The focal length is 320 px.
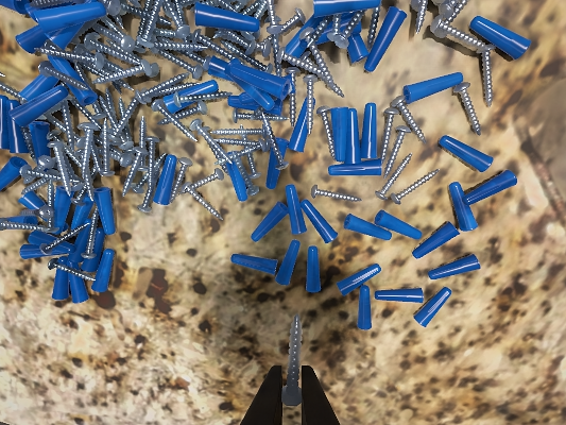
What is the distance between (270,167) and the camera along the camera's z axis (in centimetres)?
17.6

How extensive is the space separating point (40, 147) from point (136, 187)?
5.4cm

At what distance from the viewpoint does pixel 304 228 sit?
185 millimetres

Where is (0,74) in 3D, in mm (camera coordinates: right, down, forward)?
(-148, -72, 173)

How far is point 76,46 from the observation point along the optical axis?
162 mm

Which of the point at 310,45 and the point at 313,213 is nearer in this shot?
the point at 310,45

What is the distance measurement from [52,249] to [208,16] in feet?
0.520

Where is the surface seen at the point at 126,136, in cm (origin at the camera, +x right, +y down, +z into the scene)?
(-8.4, -4.1, 17.7)

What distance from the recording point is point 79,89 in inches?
6.34

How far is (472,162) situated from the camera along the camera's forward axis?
16.8 centimetres

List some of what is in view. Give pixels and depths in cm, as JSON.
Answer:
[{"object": "screw", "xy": [106, 78], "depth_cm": 15.9}, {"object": "blue anchor", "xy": [280, 277], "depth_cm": 19.5}]

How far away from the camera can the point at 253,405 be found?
0.255 feet

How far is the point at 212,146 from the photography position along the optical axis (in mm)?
168

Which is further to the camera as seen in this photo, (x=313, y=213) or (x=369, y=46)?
(x=313, y=213)

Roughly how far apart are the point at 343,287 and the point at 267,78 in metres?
0.125

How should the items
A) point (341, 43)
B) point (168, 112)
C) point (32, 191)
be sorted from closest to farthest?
1. point (341, 43)
2. point (168, 112)
3. point (32, 191)

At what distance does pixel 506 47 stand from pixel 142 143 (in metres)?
0.188

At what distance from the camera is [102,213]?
18.9 cm
